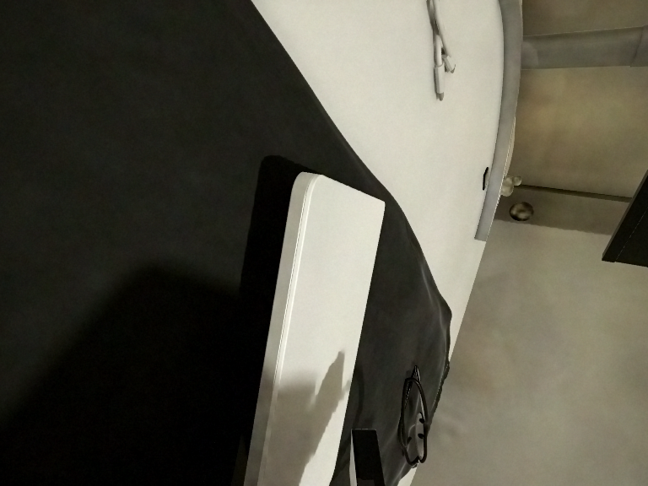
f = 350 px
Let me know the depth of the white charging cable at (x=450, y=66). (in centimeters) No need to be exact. 29 centimeters.
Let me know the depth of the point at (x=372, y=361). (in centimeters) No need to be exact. 26 centimeters.
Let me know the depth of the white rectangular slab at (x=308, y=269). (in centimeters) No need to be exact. 9 centimeters.
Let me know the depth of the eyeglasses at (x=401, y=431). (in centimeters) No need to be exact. 36 centimeters.
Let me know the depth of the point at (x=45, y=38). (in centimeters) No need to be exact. 6 centimeters.
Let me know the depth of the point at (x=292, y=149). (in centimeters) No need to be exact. 13 centimeters.
